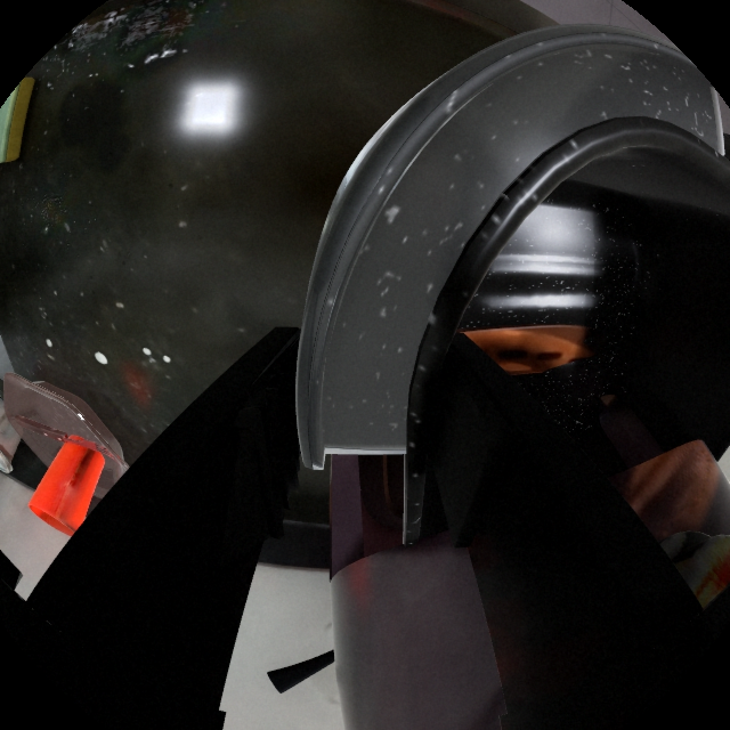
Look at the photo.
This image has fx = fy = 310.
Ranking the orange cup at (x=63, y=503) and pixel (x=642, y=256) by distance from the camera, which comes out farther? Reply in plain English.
Comparing how far the orange cup at (x=63, y=503) and pixel (x=642, y=256) are from the camera, the farther is the orange cup at (x=63, y=503).
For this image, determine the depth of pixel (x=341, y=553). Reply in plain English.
From the lens, pixel (x=341, y=553) is about 140 mm away.
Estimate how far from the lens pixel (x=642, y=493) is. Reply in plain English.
The range from the camera to pixel (x=642, y=493) is 76 mm.
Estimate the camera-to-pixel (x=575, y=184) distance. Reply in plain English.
The depth of pixel (x=575, y=184) is 121 mm.
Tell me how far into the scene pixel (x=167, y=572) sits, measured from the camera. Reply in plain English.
Looking through the camera, pixel (x=167, y=572) is about 20 mm away.
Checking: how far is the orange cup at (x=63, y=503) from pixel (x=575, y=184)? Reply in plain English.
The real-world distance between the orange cup at (x=63, y=503) and pixel (x=575, y=184) is approximately 517 mm.
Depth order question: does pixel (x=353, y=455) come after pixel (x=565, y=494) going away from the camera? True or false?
True
